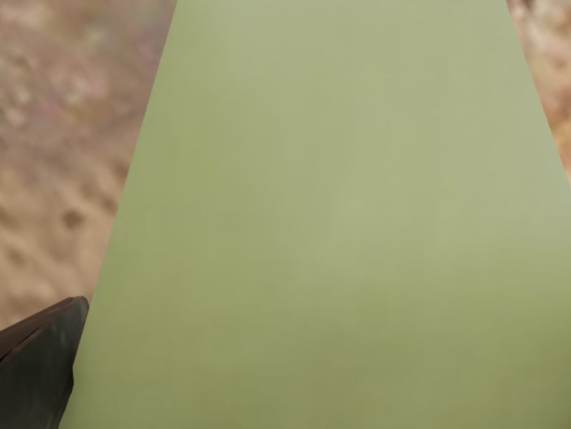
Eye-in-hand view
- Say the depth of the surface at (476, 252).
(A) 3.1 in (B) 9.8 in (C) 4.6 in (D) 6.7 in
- (C) 4.6 in
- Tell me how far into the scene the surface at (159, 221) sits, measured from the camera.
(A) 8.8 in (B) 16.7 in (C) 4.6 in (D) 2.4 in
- (C) 4.6 in
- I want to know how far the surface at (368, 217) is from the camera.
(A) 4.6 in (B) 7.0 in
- (A) 4.6 in
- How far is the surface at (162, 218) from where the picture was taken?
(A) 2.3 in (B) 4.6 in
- (B) 4.6 in
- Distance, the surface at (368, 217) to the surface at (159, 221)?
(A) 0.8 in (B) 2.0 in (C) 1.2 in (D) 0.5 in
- (C) 1.2 in
